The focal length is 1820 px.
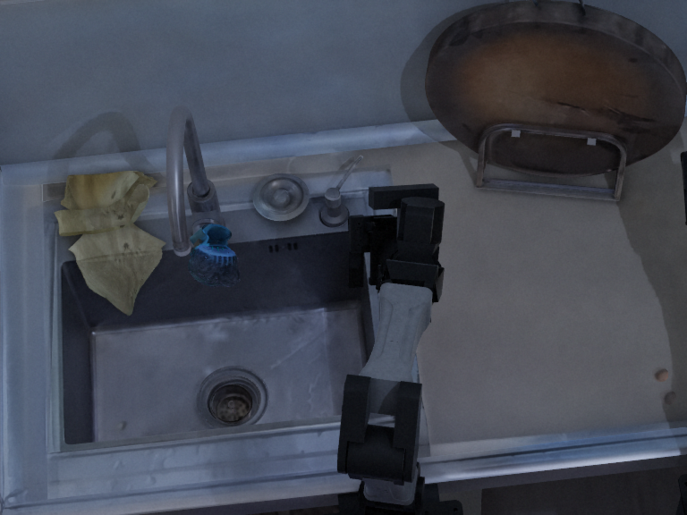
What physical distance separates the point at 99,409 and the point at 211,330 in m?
0.220

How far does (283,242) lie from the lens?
2772 millimetres

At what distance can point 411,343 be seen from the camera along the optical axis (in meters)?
2.197

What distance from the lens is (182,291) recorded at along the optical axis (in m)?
2.861

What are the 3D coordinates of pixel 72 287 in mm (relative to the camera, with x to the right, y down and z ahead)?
(-418, 46, 2815)

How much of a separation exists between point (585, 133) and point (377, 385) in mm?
679

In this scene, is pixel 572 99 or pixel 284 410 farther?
pixel 284 410

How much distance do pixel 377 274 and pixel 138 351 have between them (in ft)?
2.286

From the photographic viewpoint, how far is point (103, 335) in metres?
2.927

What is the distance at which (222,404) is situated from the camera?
2916mm

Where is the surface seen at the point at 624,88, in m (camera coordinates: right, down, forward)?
(0.395, -0.238, 2.557)

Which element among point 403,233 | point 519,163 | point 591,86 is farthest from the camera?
point 519,163

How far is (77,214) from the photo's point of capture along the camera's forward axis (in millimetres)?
2780

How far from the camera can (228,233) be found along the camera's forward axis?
8.824 feet

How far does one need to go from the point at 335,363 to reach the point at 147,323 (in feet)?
1.022

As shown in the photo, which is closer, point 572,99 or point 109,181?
point 572,99

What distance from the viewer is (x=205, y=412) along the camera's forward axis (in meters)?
2.858
